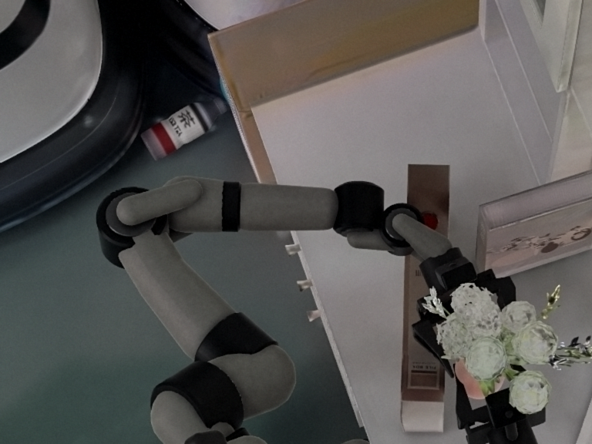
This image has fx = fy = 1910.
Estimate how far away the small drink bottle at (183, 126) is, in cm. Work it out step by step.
Real span ≈ 15.2 cm
Edge pixels: (147, 148), (216, 107)
Span in the image = √((216 - 147)² + (148 - 107)²) = 80 px
Depth = focal length · real span / span in the image = 1910 · 15.2 / 80 = 362.9 cm
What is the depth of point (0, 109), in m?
3.187
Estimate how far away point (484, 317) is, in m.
2.181
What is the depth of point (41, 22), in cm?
306.1
